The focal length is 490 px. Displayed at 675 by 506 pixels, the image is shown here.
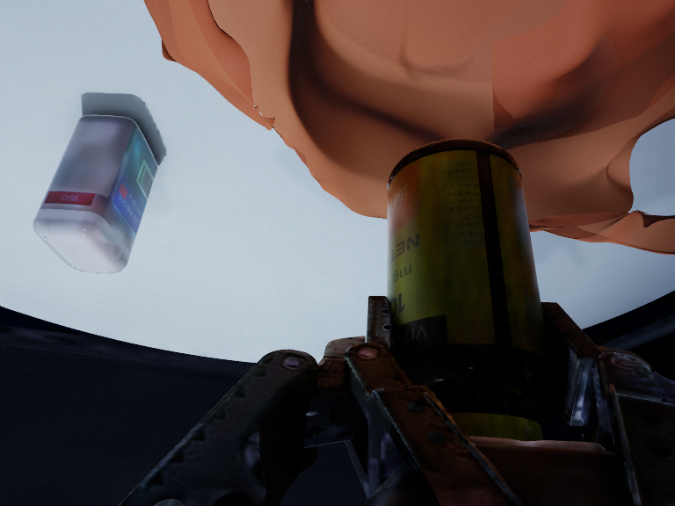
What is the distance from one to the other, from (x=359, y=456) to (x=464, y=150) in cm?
10.3

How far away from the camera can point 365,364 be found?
0.12 m

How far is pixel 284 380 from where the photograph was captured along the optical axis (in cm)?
10.9

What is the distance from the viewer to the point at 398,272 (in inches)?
6.18

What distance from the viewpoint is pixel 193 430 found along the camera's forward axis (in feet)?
0.30

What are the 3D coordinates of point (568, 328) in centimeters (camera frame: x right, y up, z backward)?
(6.7, -2.2, -14.1)

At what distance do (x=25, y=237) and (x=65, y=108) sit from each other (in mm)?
227

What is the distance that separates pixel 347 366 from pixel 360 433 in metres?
0.02

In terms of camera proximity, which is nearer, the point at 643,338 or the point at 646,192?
the point at 646,192

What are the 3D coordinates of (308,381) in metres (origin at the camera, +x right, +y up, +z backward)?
(-0.007, -0.030, -0.113)

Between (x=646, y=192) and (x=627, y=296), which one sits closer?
(x=646, y=192)

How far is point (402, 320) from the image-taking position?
0.483ft

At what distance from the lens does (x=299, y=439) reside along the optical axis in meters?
0.12

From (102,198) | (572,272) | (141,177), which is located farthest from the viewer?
(572,272)

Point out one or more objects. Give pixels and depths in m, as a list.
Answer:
- white container [101,171]: 0.303 m

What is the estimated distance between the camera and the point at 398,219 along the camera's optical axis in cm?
16.7

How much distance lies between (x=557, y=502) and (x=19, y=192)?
474mm

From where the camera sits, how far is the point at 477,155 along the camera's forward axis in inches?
6.48
